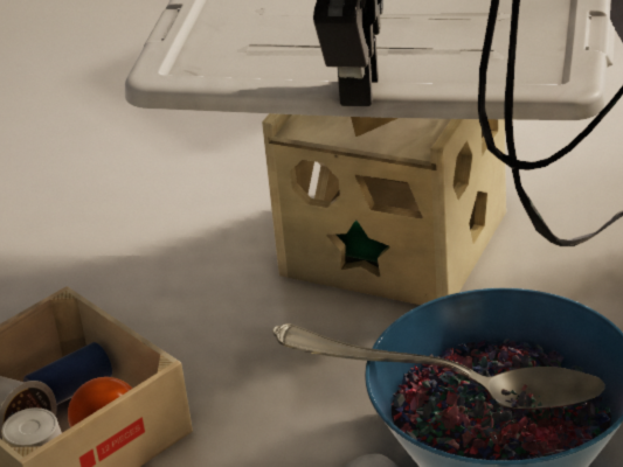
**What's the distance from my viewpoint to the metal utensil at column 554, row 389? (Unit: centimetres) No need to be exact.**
102

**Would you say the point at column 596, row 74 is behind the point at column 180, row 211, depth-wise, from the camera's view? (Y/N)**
N.

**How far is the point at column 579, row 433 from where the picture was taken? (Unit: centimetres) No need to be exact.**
98

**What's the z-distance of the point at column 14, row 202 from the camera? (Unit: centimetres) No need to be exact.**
134

